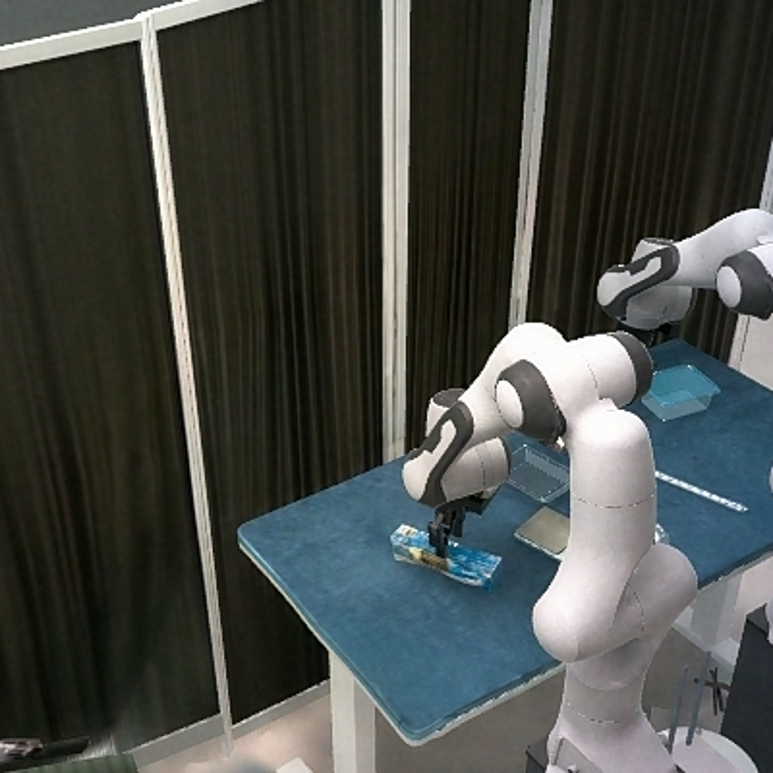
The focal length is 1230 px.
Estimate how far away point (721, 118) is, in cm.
259.3
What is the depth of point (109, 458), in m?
2.300
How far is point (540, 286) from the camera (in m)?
2.856
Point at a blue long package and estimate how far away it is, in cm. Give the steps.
Pixel: (464, 571)
Edges: (390, 538), (500, 576)
Apparent span = √((500 - 390)² + (576 - 538)²) = 116 px
Physical span ≈ 21.2 cm
Depth = focal length × physical span / apparent span = 1230 × 21.2 / 116 = 224.8 cm
